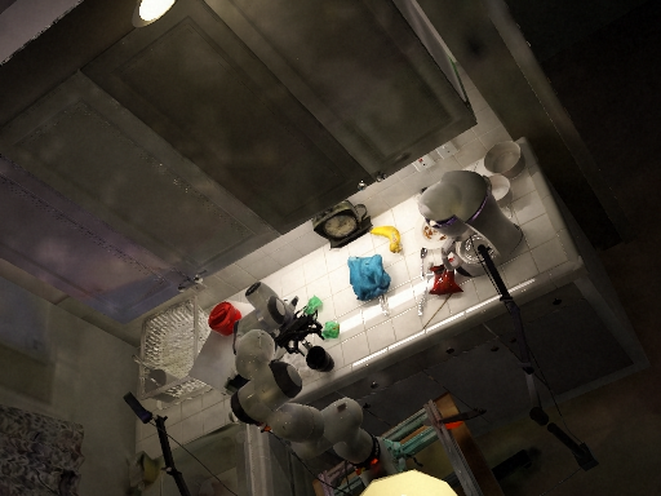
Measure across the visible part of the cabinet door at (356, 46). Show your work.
True size ≈ 36.9 cm
Edge pixels: (300, 100), (396, 9)
Size in the image = √((396 - 300)² + (100 - 9)²) = 132 px
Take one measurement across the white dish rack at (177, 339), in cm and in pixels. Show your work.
True size ≈ 42.6 cm
Edge pixels: (175, 303), (175, 404)
Size in the image = 404 - 303 = 101 px
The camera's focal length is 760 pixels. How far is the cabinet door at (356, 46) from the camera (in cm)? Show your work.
Distance = focal length × true size / size in the image = 760 × 36.9 / 132 = 212.5 cm
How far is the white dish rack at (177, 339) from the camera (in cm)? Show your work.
Distance = focal length × true size / size in the image = 760 × 42.6 / 101 = 320.6 cm
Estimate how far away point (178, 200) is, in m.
2.41
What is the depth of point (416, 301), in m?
2.77
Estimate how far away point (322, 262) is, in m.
3.14
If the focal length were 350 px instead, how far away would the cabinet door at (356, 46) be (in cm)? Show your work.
Distance = focal length × true size / size in the image = 350 × 36.9 / 132 = 97.8 cm
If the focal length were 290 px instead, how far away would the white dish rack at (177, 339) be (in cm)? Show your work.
Distance = focal length × true size / size in the image = 290 × 42.6 / 101 = 122.3 cm
